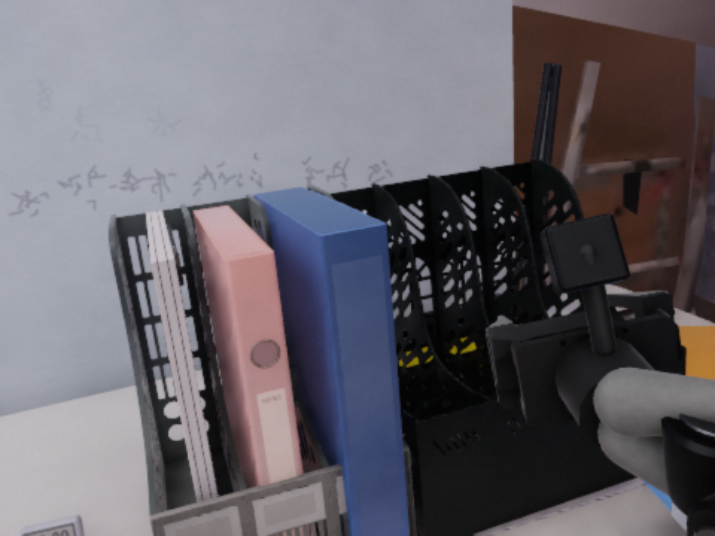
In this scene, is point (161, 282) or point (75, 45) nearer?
point (161, 282)

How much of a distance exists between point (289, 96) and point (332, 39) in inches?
4.40

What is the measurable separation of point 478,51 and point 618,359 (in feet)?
2.635

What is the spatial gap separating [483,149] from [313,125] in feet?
1.056

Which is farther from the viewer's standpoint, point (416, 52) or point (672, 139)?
point (672, 139)

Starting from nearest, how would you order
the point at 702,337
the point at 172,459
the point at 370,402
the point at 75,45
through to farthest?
the point at 370,402
the point at 172,459
the point at 75,45
the point at 702,337

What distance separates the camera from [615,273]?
1.227 ft

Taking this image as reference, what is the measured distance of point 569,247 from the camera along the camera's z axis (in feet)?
1.241

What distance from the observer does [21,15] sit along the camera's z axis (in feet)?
2.617

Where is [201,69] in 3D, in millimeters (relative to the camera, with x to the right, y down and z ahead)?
(-232, -296, 899)

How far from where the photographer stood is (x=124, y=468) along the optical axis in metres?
0.760

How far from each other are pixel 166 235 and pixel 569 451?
1.481 feet

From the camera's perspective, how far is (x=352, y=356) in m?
0.511

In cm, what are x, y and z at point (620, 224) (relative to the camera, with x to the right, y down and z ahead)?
(71.3, -11.9, 170.1)

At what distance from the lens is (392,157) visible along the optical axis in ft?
3.434

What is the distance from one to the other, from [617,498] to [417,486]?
0.222 meters

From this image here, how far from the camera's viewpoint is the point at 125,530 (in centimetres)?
64.9

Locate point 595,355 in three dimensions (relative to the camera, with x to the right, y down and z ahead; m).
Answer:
(0.148, 0.054, 0.389)

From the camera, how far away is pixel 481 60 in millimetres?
1063

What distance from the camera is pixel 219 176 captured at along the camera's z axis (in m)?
0.947

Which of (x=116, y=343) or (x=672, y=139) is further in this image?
(x=672, y=139)

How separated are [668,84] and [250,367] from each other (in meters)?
1.527

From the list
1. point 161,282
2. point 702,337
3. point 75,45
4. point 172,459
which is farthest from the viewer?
point 702,337
